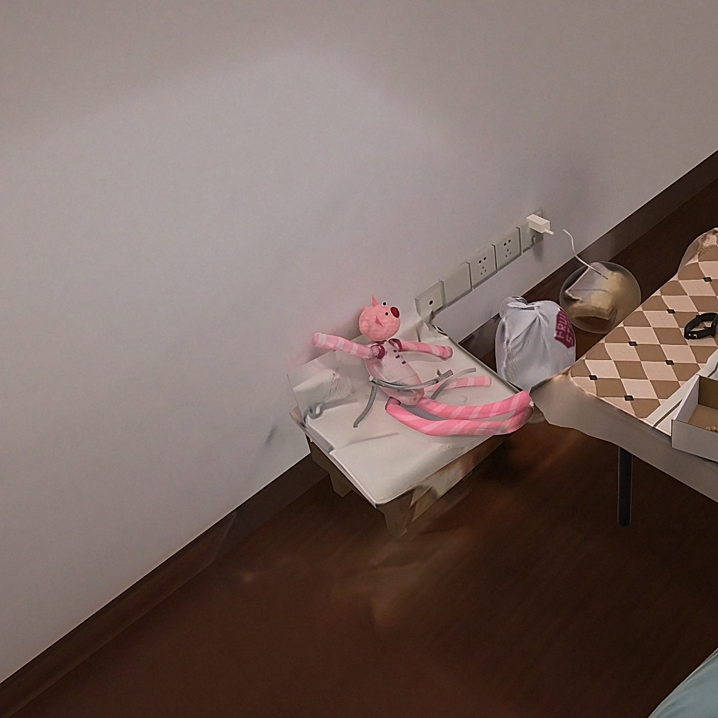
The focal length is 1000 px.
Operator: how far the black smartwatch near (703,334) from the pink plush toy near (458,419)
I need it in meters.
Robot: 0.55m
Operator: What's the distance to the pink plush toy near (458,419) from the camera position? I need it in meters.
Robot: 2.19m
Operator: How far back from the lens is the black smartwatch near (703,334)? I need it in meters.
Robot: 1.91m
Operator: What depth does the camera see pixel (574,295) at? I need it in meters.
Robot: 2.57m
